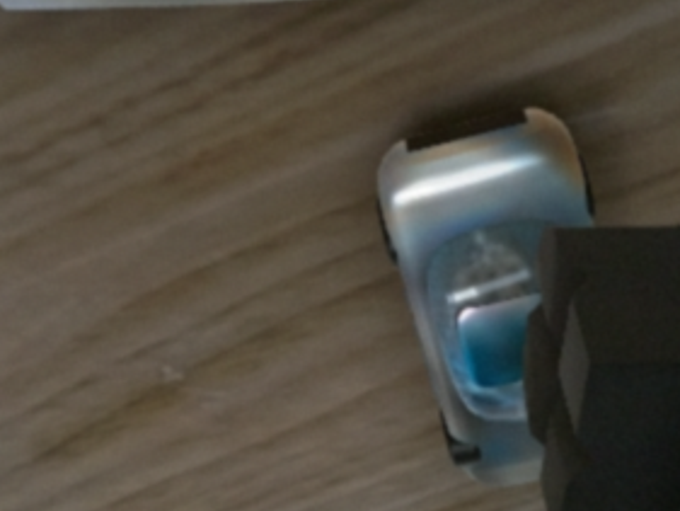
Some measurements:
[request] How far away does the surface at (596, 161) sit from the point where this was shot?
[1] 0.11 metres
[2] 0.22 metres
[reply] [2]
[request] Any idea how far the surface at (240, 316) is from the surface at (39, 253)?
[1] 0.06 metres
[2] 0.03 metres
[reply] [2]
[request] depth from camera for the surface at (240, 316)
[1] 0.06 metres
[2] 0.11 metres
[3] 0.03 metres
[4] 0.24 metres
[reply] [4]
[request] Quick one: depth of the surface at (323, 471)?
[1] 0.50 metres
[2] 0.26 metres
[reply] [2]
[request] does the camera sit more than 0.1 metres from the surface at (66, 233)
[1] Yes
[2] No
[reply] [1]
[request] Using depth, how far is the surface at (301, 102) from the surface at (596, 161)?
[1] 0.02 metres
[2] 0.09 metres
[3] 0.05 metres
[reply] [3]
